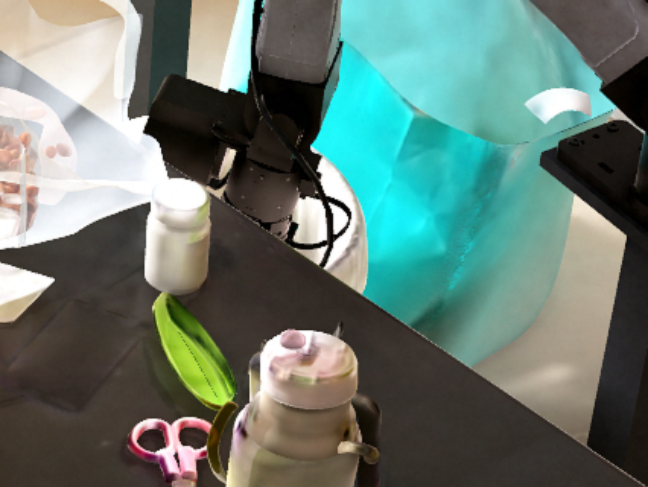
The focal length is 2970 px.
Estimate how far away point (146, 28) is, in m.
2.71
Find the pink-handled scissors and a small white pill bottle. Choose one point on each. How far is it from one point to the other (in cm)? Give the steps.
Pink-handled scissors: pixel (168, 461), depth ≈ 180.7 cm
Small white pill bottle: pixel (165, 253), depth ≈ 192.3 cm
Difference across the image ≈ 12.8 cm
Depth difference = 192.3 - 180.7 = 11.6 cm
Distance = √(difference across the image² + depth difference²) = √(12.8² + 11.6²) = 17.3 cm
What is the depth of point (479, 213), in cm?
239.2
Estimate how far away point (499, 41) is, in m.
2.65
